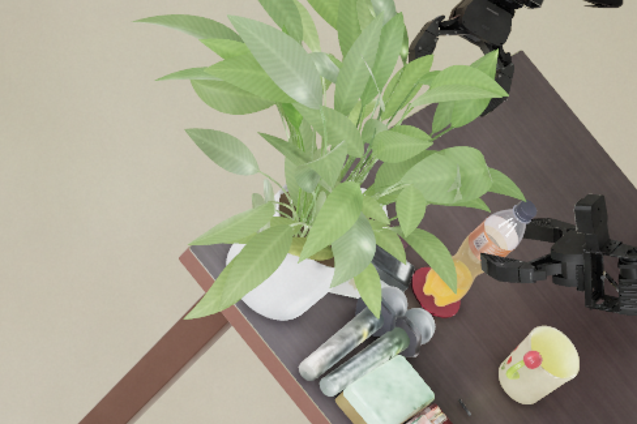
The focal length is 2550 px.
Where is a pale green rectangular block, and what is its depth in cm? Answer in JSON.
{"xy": [373, 392], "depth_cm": 368.6}
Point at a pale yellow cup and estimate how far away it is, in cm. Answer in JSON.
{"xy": [554, 350], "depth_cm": 391.6}
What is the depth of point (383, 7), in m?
3.420
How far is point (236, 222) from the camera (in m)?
3.311
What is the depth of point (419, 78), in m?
3.451
